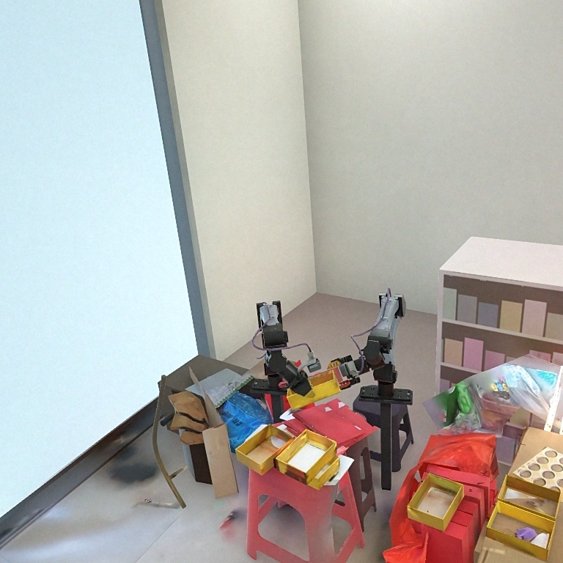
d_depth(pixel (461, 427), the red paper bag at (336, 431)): 46 centimetres
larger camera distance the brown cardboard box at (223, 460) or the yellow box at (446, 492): The brown cardboard box
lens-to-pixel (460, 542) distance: 159 centimetres
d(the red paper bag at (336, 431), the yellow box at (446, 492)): 42 centimetres
